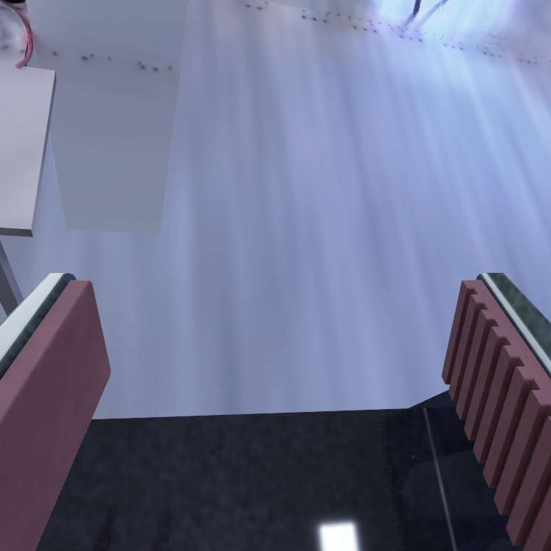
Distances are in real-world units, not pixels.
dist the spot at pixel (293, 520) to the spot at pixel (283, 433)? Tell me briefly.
Just about 59 mm.
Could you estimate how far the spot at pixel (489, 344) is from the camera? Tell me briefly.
Roughly 67 mm from the viewpoint.
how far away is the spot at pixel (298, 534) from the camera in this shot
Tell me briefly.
Its depth is about 345 mm.
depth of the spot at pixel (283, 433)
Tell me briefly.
Depth: 374 mm.
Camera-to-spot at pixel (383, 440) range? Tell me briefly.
The camera is 393 mm from the spot at pixel (383, 440).
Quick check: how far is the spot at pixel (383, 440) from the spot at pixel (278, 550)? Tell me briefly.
Around 115 mm.
